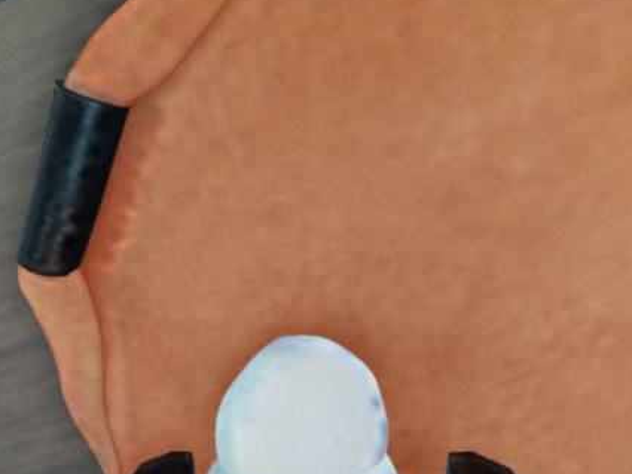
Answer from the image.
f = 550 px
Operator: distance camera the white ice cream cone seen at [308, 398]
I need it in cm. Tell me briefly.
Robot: The distance between the lens and the white ice cream cone seen at [308, 398] is 10.7cm.
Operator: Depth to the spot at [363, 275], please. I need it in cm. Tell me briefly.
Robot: The depth of the spot at [363, 275] is 13.1cm.
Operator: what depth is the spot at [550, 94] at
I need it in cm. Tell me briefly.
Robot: The spot at [550, 94] is at a depth of 12.0cm.
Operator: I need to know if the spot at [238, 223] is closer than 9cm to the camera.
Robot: no
